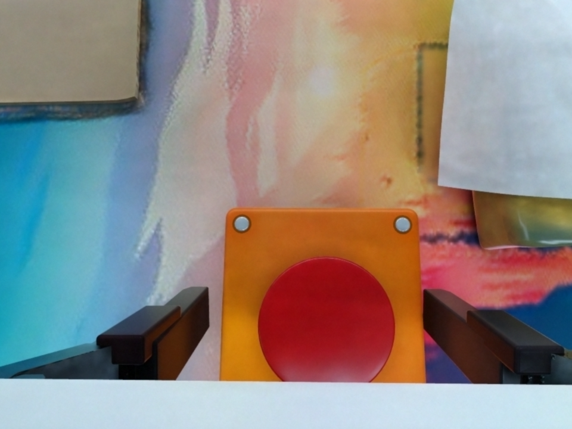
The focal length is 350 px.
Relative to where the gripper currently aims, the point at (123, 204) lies 10.4 centimetres to the left and 3.9 centimetres up.
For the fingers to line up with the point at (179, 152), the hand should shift 7.5 centimetres to the left.
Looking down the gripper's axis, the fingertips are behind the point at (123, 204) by 5.6 centimetres.
